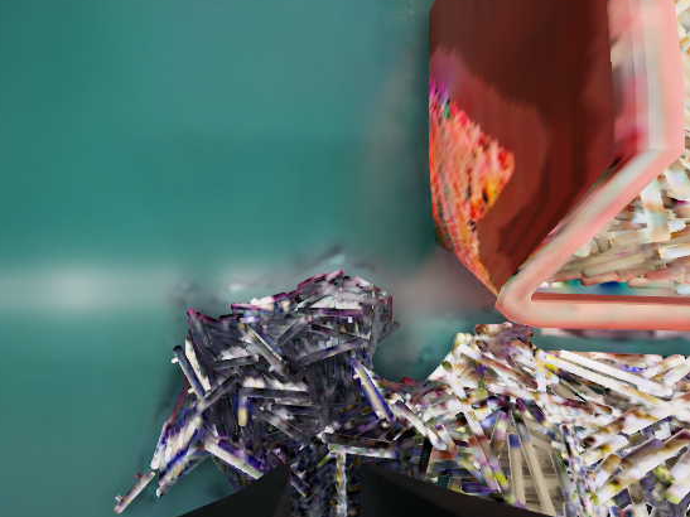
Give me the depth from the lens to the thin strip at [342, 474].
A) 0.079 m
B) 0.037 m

A)

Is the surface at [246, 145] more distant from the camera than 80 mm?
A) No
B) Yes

B)

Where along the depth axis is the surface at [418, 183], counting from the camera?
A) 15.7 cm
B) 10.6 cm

B)

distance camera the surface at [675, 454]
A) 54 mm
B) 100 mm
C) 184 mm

B)

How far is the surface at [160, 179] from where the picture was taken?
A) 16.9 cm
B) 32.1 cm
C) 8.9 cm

C)

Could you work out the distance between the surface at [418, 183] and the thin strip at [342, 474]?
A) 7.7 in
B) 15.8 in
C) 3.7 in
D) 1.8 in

C)

